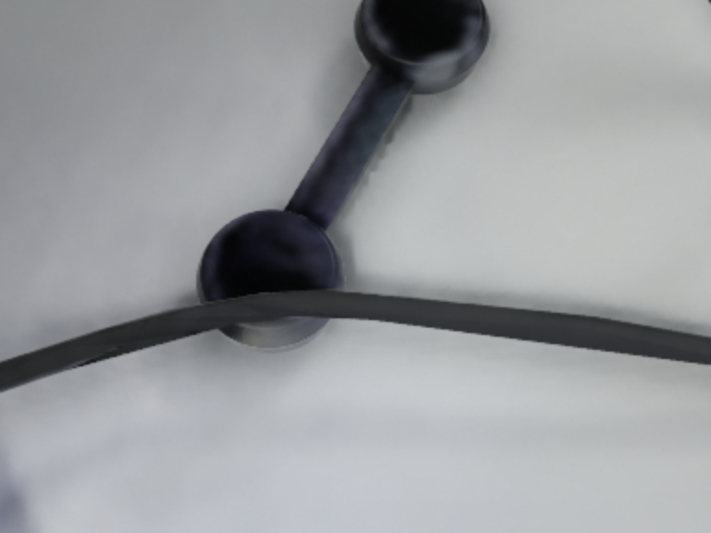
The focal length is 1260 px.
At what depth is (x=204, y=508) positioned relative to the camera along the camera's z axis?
0.715 ft

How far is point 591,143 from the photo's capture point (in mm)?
249

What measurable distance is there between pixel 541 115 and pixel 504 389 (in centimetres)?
5.9

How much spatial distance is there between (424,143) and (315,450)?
0.066 m

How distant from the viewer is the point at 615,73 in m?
0.256

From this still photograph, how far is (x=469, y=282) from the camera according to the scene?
236 mm

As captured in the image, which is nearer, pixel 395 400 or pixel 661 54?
pixel 395 400

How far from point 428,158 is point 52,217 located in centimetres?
7.3

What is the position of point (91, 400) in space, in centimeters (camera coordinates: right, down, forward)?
(-4.7, 2.4, 22.7)

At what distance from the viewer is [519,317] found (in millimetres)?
215

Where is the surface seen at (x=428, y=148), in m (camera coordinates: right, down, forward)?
(0.014, -0.023, 0.249)

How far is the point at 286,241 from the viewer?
0.226 metres

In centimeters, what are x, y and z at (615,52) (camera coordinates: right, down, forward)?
(5.3, -4.3, 25.8)

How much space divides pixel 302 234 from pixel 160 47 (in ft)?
0.195

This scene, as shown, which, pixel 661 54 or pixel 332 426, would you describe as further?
pixel 661 54

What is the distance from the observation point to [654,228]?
0.241 m

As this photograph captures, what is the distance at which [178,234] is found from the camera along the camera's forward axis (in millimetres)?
241

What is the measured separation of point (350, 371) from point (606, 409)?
46 mm

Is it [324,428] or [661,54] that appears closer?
[324,428]

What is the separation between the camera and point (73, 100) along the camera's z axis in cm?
25.4

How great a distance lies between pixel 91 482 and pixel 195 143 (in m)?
0.070
